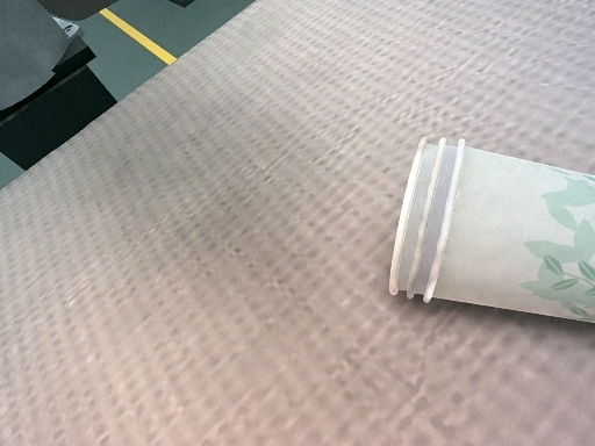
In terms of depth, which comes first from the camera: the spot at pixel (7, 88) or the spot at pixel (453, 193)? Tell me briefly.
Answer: The spot at pixel (453, 193), by the look of it.
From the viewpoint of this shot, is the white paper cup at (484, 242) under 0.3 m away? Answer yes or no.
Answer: Yes.
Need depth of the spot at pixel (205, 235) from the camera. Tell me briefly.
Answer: 0.257 m or so.
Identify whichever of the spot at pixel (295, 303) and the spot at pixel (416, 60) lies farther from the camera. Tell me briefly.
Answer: The spot at pixel (416, 60) is further away.
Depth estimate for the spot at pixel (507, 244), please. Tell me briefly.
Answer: It's 0.135 m away.
